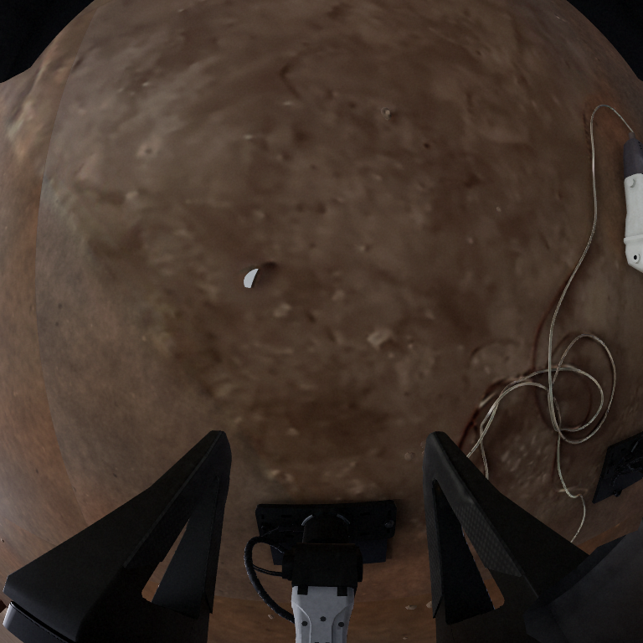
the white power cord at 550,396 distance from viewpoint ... 357 mm.
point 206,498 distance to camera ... 83 mm.
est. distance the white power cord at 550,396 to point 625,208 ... 383 mm.
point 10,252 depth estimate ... 389 mm.
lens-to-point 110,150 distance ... 372 mm.
